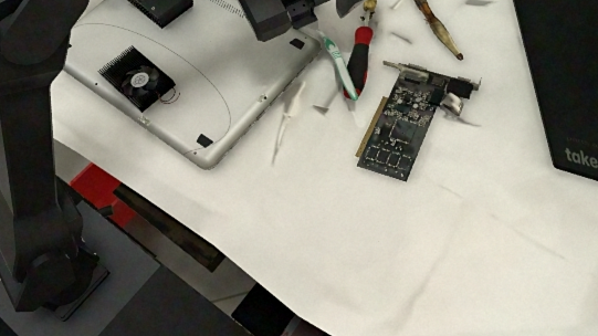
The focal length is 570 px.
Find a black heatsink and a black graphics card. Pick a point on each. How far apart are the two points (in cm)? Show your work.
Black heatsink: pixel (121, 70), depth ≈ 74.9 cm
Black graphics card: pixel (411, 87), depth ≈ 73.9 cm
Gap in the image plane ≈ 38.5 cm
Depth gap = 74.9 − 73.9 = 1.0 cm
Straight-line distance = √(gap in the image plane² + depth gap²) = √(38.5² + 1.0²) = 38.5 cm
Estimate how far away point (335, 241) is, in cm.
63.7
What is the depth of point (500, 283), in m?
0.60
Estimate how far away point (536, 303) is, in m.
0.59
